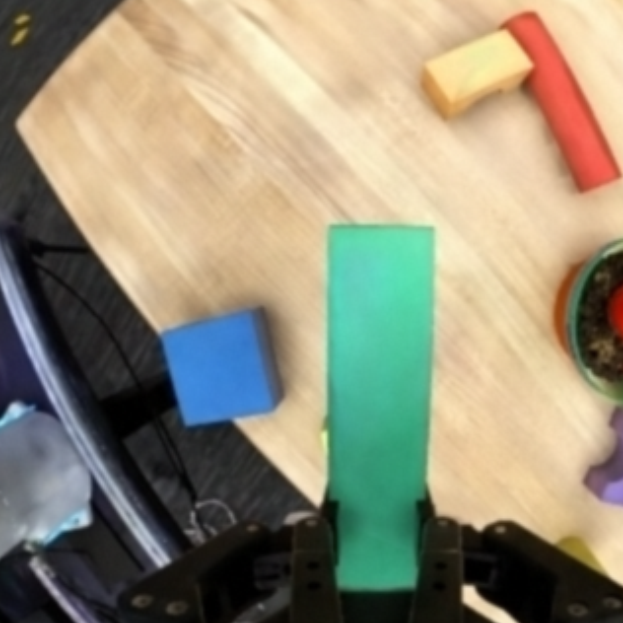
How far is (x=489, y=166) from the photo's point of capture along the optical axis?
313mm

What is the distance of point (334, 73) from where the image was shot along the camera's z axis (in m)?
0.326

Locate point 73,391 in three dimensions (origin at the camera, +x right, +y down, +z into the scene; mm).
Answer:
(-299, 96, 499)

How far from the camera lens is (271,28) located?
331 millimetres

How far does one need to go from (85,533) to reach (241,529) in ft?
1.785

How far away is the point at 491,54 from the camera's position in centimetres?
26.8

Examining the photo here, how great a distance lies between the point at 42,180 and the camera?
4.811 feet

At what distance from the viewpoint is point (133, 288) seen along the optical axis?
0.366 meters

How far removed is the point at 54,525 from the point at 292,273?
1.365 ft

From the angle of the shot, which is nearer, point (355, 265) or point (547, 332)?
point (355, 265)

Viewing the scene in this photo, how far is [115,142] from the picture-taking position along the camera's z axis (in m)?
0.360

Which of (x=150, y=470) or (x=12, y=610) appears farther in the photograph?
(x=150, y=470)

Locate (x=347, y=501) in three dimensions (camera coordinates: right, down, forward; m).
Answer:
(0.012, 0.071, 0.155)

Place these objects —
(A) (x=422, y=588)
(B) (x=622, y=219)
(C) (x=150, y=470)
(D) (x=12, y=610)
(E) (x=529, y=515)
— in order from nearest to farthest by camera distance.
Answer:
(A) (x=422, y=588) → (B) (x=622, y=219) → (E) (x=529, y=515) → (D) (x=12, y=610) → (C) (x=150, y=470)

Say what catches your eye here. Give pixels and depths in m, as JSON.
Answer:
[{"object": "red cylinder", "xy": [584, 154], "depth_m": 0.268}, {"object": "tan block", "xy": [442, 77], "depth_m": 0.276}, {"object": "blue block", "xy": [211, 369], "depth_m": 0.320}]

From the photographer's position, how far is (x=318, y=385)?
0.347 metres

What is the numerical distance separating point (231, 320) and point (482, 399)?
20.1 cm

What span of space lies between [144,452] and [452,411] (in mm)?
1424
